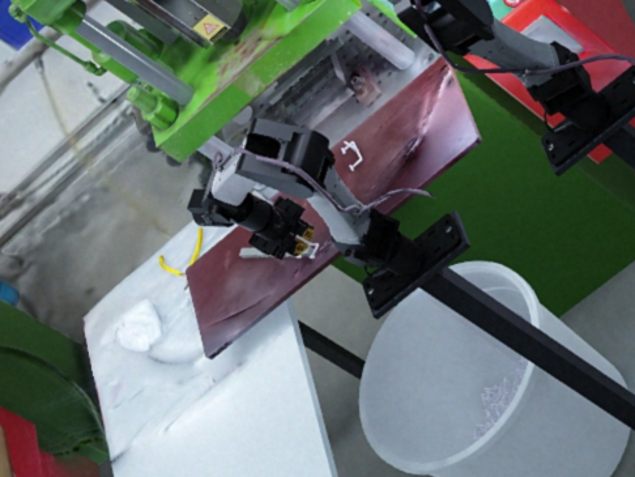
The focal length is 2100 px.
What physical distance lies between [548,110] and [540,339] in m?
0.535

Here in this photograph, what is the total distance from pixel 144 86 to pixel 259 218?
0.497m

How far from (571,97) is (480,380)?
41.99 inches

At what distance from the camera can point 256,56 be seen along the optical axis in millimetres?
3653

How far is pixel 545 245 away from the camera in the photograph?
13.549 ft

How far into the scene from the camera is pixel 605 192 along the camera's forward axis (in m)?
4.067

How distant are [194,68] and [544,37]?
2.064 ft

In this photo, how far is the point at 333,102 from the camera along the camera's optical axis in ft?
12.599

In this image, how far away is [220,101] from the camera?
3696 mm

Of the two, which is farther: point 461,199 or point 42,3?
point 461,199

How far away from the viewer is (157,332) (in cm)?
400.7

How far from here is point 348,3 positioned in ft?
11.826

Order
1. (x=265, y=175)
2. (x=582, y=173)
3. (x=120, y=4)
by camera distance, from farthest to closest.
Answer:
(x=582, y=173) > (x=120, y=4) > (x=265, y=175)

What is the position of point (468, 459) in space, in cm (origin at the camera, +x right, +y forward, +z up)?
(27.3, 379.4, -40.0)

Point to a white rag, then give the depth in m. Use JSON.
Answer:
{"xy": [149, 329], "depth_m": 4.010}

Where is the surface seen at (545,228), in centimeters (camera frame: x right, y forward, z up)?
(44.6, 409.6, 2.0)

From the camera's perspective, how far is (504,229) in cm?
407.5

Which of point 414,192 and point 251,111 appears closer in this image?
point 414,192
